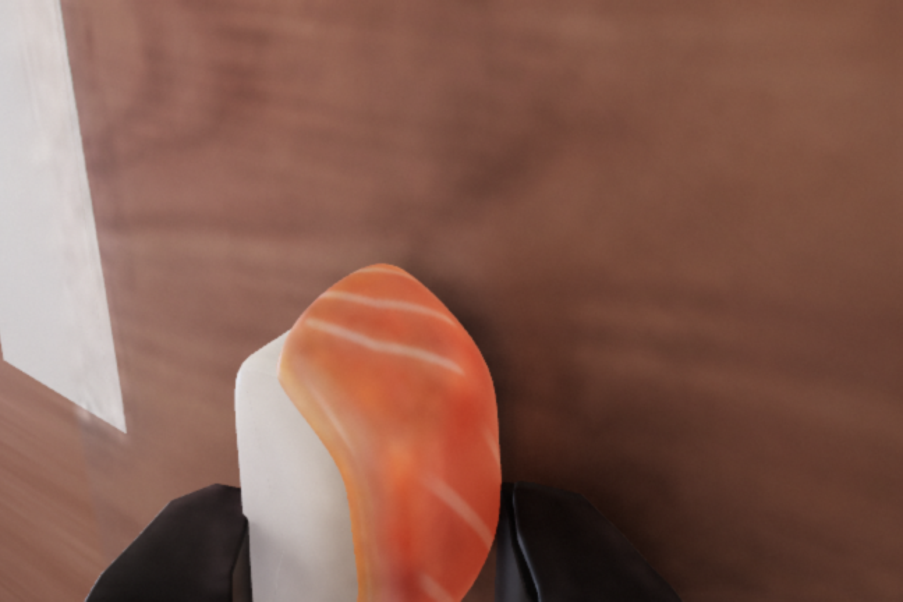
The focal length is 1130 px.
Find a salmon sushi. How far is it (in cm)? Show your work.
Pixel: (388, 418)
Opposite edges: (237, 443), (498, 427)
Apparent span = √((498 − 237)² + (443 − 427)²) = 261 px
Real span ≈ 3.3 cm
Distance from the camera = focal length × real span / apparent span = 1130 × 3.3 / 261 = 14.3 cm
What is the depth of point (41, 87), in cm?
21.0
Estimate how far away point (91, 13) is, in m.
0.19
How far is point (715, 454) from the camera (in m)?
0.14
